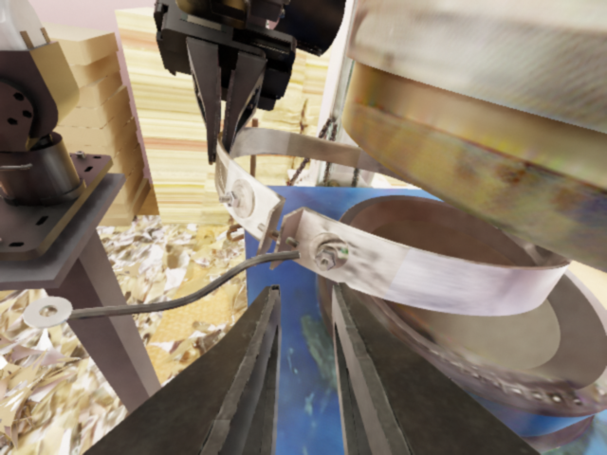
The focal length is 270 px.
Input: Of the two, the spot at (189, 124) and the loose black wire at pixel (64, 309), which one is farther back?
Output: The spot at (189, 124) is deeper.
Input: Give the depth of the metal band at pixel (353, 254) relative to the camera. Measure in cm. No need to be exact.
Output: Roughly 13 centimeters from the viewpoint.
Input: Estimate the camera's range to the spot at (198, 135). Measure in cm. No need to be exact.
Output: Its depth is about 133 centimeters.
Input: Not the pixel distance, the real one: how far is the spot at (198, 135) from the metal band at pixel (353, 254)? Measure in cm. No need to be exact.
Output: That's roughly 140 centimeters.
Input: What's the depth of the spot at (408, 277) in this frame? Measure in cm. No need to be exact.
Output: 13 centimeters.
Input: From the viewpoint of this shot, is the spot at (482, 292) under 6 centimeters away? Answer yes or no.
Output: No
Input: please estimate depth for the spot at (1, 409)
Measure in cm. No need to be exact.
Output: Roughly 71 centimeters.
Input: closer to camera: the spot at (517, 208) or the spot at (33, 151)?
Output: The spot at (517, 208), it seems.
